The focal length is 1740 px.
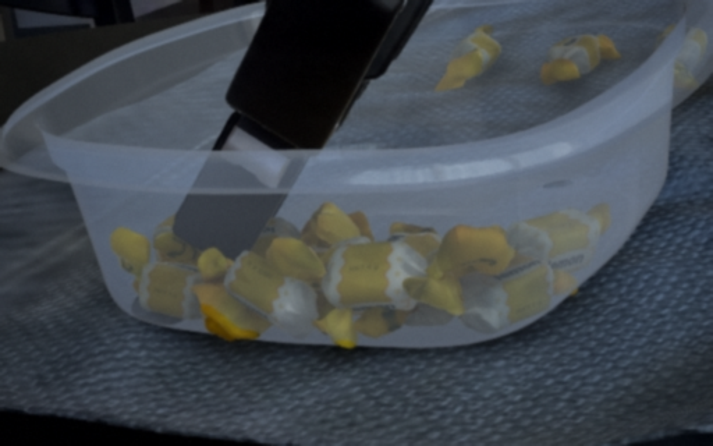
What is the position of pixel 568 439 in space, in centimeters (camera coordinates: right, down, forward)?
(4.4, 4.5, 35.9)

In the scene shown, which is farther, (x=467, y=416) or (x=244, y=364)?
(x=244, y=364)

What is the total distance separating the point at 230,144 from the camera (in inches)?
17.16

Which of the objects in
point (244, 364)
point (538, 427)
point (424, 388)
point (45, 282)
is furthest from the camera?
point (45, 282)

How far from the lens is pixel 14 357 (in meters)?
0.448

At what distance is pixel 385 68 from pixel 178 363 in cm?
9.0

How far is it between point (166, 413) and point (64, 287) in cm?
10.1

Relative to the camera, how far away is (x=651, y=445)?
369mm

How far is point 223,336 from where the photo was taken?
43.2 centimetres

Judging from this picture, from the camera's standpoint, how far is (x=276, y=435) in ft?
1.274

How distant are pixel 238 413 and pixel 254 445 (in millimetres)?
10

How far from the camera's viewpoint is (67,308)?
0.475 meters

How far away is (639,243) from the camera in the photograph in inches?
18.42

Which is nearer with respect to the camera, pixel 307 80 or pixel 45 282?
pixel 307 80

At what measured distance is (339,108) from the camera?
407 mm

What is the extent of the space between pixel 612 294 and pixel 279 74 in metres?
0.101

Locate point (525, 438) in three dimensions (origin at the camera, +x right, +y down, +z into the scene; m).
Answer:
(0.035, 0.045, 0.365)

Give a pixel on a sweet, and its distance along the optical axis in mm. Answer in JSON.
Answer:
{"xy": [240, 333], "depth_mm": 426}
